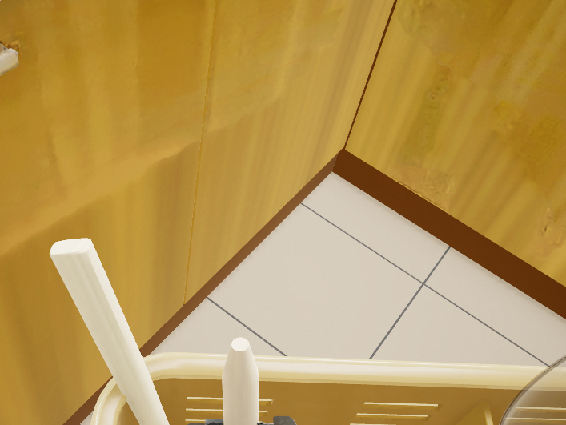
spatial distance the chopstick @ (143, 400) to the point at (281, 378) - 3.3 cm.
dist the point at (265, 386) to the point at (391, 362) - 3.2 cm.
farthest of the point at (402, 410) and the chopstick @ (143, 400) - The point at (402, 410).
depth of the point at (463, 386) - 16.5 cm.
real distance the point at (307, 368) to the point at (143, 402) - 3.9 cm.
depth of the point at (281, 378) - 15.7 cm.
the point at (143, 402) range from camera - 14.9 cm.
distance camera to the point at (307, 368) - 15.9 cm.
